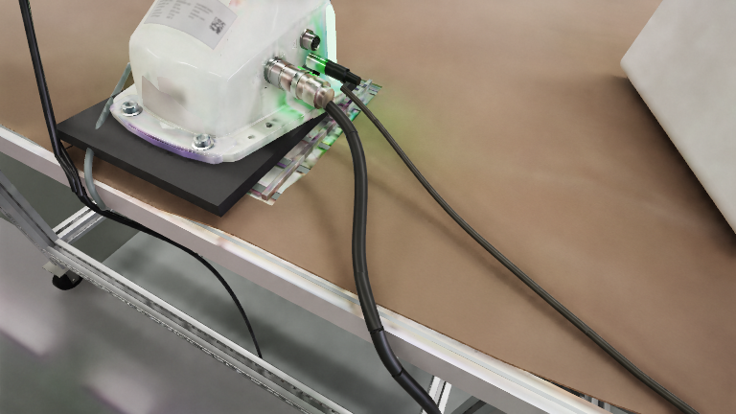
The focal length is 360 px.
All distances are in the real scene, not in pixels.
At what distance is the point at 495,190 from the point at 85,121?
1.203 ft

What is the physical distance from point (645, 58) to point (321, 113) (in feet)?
1.419

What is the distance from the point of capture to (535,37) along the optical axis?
0.597 m

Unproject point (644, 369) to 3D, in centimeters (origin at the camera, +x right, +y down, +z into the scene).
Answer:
(18.4, 10.8, 24.1)

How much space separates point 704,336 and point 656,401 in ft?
0.247

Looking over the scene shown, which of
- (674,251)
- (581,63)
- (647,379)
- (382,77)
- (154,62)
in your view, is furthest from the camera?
(581,63)

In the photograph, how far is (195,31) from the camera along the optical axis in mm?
272

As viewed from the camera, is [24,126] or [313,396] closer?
[24,126]

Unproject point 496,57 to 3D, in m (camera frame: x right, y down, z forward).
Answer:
(0.188, -0.218, 0.530)

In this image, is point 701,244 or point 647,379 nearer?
point 647,379

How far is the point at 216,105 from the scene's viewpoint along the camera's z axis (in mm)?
284

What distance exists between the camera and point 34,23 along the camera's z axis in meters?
0.446

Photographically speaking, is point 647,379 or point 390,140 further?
point 390,140

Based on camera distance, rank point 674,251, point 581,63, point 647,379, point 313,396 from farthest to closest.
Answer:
point 313,396 → point 581,63 → point 674,251 → point 647,379

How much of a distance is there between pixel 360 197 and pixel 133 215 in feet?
0.642

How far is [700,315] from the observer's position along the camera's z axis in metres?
0.273

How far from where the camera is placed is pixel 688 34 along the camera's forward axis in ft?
1.335

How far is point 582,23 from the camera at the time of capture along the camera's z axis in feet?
2.195

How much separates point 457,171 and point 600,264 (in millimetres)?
143

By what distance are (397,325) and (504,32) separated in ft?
1.810

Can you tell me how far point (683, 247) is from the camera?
318 mm

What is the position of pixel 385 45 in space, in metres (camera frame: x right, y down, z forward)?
(0.025, -0.230, 0.515)

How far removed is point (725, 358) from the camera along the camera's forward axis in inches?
9.90
